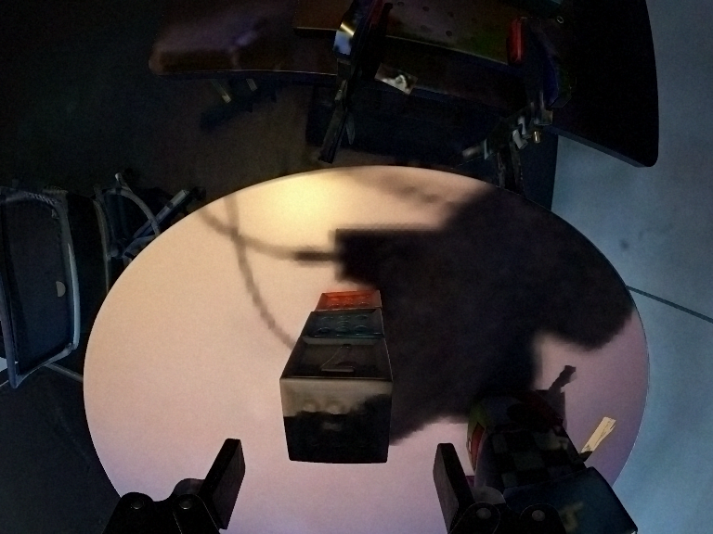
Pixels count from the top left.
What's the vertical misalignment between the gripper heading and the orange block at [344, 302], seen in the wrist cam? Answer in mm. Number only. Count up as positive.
25
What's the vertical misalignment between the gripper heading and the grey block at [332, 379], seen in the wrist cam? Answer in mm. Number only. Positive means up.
27
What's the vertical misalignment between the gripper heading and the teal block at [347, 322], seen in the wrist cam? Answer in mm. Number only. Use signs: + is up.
26
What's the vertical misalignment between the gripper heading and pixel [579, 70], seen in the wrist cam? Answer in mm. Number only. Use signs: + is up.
281
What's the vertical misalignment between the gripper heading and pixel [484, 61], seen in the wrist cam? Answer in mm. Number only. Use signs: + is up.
258
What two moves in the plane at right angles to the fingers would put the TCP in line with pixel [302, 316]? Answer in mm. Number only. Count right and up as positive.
-44, 1
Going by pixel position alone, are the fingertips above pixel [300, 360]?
no
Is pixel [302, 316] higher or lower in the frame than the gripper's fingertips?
higher
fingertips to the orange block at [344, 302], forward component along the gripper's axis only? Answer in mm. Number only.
144
